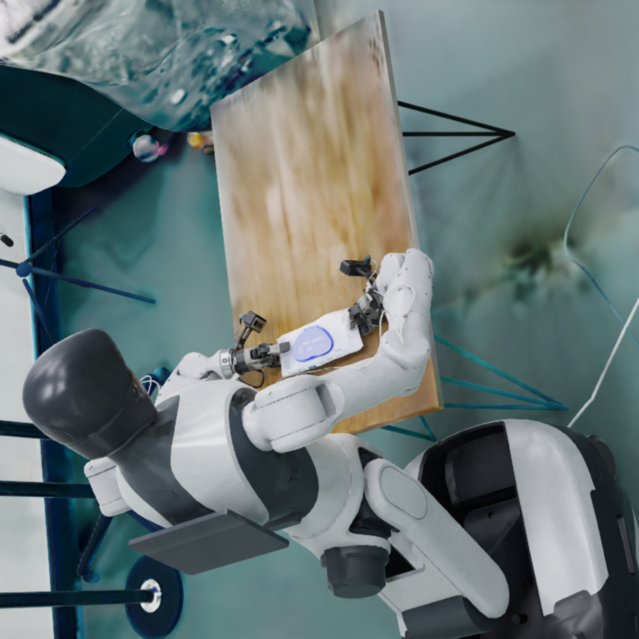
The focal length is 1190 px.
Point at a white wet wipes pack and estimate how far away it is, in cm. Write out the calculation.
Location: (316, 347)
Edges: (309, 323), (325, 363)
Size in pixels = √((325 - 309)² + (363 - 323)²) = 43 px
True size ≈ 10.6 cm
Depth = focal length × true size / size in pixels = 1190 × 10.6 / 43 = 293.3 cm
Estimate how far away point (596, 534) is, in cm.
277.1
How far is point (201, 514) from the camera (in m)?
2.228
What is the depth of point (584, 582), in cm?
273.2
